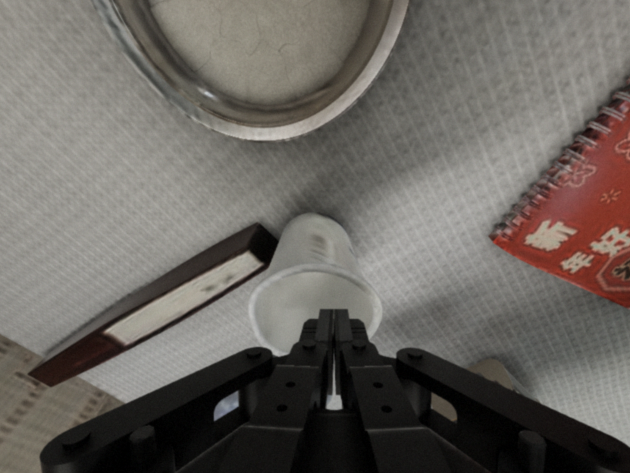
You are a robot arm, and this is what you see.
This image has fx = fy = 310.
The camera sees the long dark red box at pixel (x=227, y=268) at a depth of 22.2 cm.
The steel bowl at pixel (x=276, y=123) lies at a distance from the long dark red box at pixel (x=227, y=268) of about 10.9 cm.
Relative to the camera, the steel bowl at pixel (x=276, y=123) sits at a depth of 16.2 cm.
Between pixel (x=215, y=209) and pixel (x=346, y=108), the one more in the foreground is pixel (x=346, y=108).
Looking through the camera, pixel (x=540, y=260) is about 22.6 cm away.
Along the camera's viewing axis, pixel (x=280, y=154) is 20.8 cm out.
Compared with pixel (x=111, y=472), pixel (x=532, y=1) is farther from the lens by 8.9 cm.
Pixel (x=42, y=152) is at a depth of 21.5 cm.
